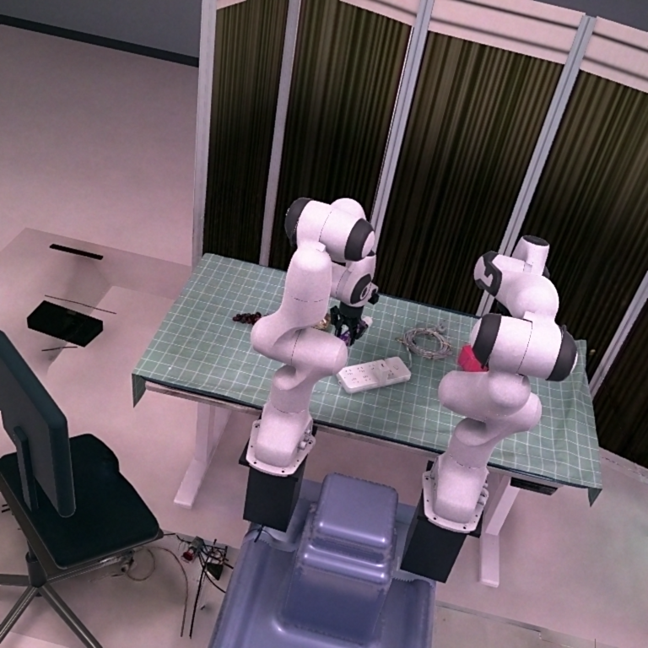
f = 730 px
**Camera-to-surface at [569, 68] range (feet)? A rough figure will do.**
8 feet

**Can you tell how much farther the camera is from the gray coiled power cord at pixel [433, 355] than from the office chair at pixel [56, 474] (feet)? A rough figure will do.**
2 feet

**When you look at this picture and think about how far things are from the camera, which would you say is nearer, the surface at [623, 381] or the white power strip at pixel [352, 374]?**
the white power strip at pixel [352, 374]

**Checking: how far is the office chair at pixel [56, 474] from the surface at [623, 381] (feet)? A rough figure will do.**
7 feet

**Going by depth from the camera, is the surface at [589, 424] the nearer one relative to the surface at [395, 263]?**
yes

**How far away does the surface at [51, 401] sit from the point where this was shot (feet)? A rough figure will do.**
6 feet

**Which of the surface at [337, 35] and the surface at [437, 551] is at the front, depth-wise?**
the surface at [437, 551]

